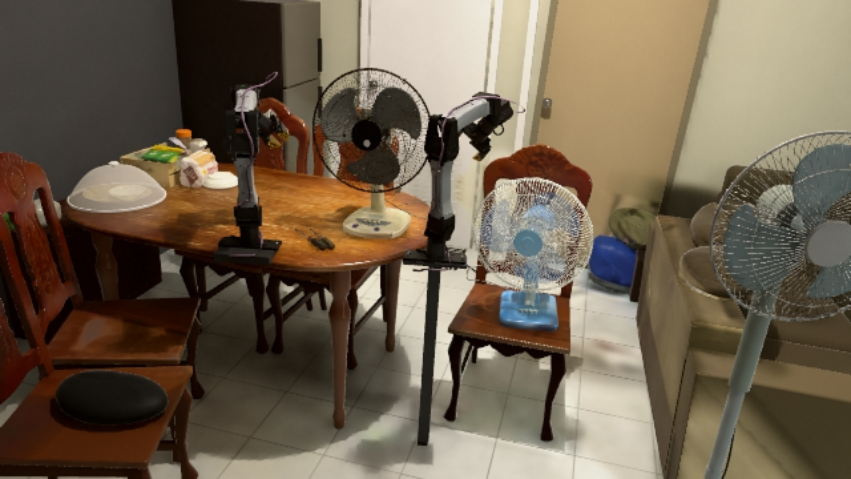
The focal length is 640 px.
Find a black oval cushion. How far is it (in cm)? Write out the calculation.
Location: (103, 399)
Edges: (55, 397), (167, 397)
Apparent size = 167 - 55 = 112 px
Real size ≈ 29.9 cm
Depth = focal length * real size / apparent size = 640 * 29.9 / 112 = 170.9 cm
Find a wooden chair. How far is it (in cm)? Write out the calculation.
Location: (478, 327)
Edges: (452, 337), (565, 359)
Apparent size = sqrt((565 - 452)^2 + (359 - 337)^2) = 115 px
Real size ≈ 41.8 cm
Depth = focal length * real size / apparent size = 640 * 41.8 / 115 = 232.6 cm
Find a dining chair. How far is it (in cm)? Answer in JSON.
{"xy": [321, 284], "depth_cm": 268.9}
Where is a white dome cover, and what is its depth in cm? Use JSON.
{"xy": [138, 190], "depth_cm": 244.3}
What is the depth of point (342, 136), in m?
2.172
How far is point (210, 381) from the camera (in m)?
2.682
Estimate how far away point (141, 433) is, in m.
1.725
